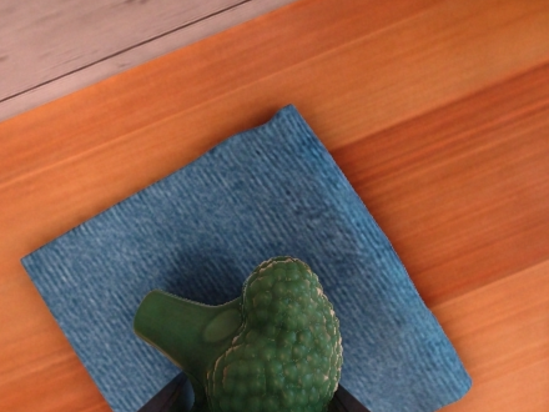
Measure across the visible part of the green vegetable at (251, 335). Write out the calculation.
Actual size ≈ 4.9 cm
Opposite edges: (138, 335), (340, 335)
Size in the image = 340 − 138 = 202 px
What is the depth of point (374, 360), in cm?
12.1
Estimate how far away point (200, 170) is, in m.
0.120
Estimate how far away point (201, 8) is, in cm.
10.4
